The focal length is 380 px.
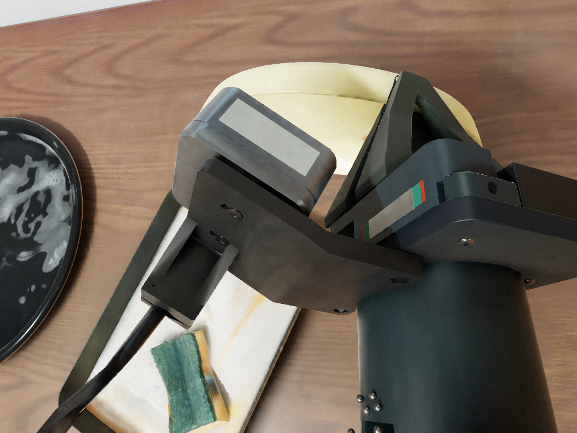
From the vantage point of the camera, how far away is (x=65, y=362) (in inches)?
17.20

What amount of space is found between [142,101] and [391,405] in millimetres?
514

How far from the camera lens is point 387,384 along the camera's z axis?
111mm

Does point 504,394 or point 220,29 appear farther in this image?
point 220,29

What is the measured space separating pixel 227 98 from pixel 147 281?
0.06 m

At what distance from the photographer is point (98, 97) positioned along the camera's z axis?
540 mm

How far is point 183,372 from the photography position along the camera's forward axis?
0.37 metres

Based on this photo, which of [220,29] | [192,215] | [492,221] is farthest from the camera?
[220,29]

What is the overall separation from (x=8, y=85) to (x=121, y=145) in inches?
10.30

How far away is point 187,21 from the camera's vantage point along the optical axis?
1.761 feet

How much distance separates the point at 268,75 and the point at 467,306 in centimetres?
13.8

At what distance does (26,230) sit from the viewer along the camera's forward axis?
1.643 feet

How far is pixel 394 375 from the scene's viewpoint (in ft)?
0.36

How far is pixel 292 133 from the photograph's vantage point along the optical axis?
108 mm

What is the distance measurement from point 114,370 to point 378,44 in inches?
17.66

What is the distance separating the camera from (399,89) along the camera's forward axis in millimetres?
166

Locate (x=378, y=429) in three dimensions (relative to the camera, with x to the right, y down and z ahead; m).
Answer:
(0.026, 0.060, 0.108)

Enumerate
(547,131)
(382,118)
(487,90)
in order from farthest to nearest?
(487,90) > (547,131) > (382,118)

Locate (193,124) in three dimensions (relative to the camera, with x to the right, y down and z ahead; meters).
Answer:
(-0.025, -0.024, 0.100)

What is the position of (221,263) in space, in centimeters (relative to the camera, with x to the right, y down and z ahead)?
(-2.1, 1.5, 12.1)

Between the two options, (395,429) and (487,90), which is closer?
(395,429)

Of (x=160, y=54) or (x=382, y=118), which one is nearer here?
(x=382, y=118)

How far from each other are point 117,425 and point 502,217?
1.392 ft
